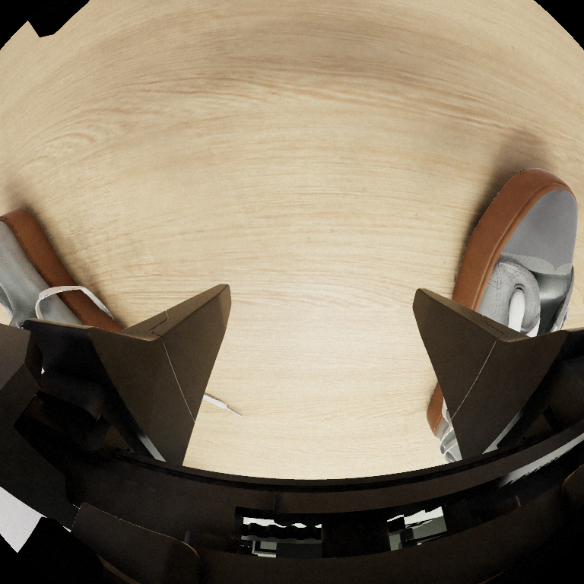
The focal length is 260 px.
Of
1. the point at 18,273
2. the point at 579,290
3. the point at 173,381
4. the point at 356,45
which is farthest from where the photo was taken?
the point at 579,290

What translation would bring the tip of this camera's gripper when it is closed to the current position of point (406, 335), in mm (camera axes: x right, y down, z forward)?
(70, 30, 68)

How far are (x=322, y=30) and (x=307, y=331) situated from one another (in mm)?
189

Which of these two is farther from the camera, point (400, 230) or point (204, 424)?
point (204, 424)

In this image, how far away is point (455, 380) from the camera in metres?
0.07

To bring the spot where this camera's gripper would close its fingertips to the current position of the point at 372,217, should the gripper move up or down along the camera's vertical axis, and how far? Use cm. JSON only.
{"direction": "up", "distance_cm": 4.4}

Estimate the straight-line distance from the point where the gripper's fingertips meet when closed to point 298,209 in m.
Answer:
0.06

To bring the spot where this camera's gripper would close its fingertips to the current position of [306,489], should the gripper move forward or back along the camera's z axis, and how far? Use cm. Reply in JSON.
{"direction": "back", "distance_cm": 7.2}

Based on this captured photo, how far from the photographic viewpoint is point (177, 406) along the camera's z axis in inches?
2.63

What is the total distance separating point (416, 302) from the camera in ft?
0.35

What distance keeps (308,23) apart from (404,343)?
0.22 meters

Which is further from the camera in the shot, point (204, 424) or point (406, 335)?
point (204, 424)

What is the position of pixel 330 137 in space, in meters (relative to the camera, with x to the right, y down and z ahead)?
(0.020, -0.080, 0.119)

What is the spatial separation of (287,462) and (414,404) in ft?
0.59

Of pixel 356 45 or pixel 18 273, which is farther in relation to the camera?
pixel 18 273

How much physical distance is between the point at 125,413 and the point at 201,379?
0.120ft

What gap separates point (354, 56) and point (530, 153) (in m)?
0.13

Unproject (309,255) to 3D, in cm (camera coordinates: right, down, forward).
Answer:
(1.0, -2.2, 15.2)

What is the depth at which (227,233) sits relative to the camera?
0.484ft

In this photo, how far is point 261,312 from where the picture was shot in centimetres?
17.3

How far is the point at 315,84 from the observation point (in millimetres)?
104

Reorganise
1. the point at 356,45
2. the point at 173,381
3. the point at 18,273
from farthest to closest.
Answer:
the point at 18,273 → the point at 356,45 → the point at 173,381

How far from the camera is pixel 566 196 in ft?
0.26

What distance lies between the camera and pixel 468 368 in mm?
69

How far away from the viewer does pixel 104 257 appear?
157 mm

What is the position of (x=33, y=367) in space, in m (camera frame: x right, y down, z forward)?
(-0.045, 0.013, 0.028)

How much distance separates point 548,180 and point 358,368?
7.34 inches
